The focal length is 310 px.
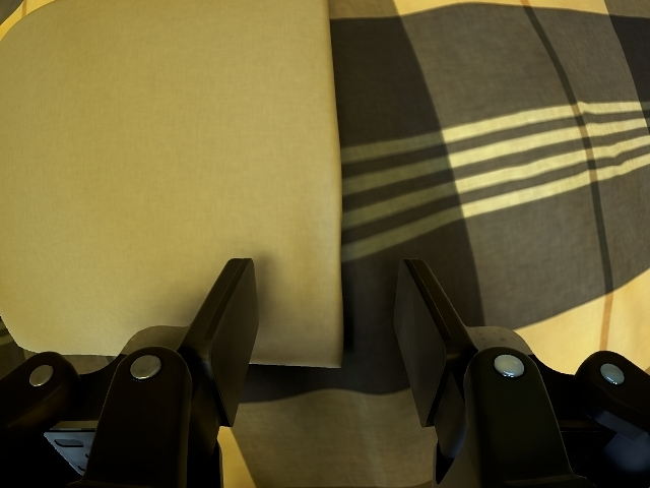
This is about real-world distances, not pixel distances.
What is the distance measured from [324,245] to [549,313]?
119mm

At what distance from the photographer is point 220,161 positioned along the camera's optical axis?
103 mm

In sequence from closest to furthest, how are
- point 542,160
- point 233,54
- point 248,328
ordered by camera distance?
point 248,328 → point 233,54 → point 542,160

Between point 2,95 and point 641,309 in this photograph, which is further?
point 641,309

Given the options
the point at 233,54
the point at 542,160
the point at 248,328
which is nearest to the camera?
the point at 248,328

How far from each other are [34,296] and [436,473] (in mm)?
181

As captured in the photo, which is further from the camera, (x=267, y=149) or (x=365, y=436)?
(x=365, y=436)

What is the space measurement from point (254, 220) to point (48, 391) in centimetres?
8.5

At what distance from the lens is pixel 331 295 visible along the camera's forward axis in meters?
0.114

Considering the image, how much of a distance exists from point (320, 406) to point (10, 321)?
0.183m

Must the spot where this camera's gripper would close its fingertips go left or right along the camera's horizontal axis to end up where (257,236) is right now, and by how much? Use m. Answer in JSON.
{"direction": "left", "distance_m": 0.024}

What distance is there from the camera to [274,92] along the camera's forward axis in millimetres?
99

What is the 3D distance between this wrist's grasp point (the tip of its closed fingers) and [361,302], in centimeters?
3.8

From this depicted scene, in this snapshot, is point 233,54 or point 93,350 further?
point 93,350

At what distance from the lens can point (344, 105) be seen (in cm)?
11.5

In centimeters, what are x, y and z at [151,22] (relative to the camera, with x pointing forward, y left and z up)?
(8.9, 6.8, 8.6)

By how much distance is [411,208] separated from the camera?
0.125 meters

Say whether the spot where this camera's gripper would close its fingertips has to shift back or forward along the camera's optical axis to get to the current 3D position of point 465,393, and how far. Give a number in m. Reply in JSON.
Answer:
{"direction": "back", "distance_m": 0.046}

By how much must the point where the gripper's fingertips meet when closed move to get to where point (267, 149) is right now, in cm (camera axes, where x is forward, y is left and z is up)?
(1.8, 2.0, 4.5)

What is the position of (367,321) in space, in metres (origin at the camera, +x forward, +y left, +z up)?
(0.119, -0.016, -0.030)

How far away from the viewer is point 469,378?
38mm

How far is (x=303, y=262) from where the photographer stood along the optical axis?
0.112m

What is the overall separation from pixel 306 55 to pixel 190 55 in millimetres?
43

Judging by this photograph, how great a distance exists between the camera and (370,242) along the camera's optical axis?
0.381 feet

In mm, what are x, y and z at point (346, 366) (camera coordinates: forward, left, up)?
(131, -10, -54)

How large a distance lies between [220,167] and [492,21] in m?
0.144

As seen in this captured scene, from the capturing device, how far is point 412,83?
125 millimetres
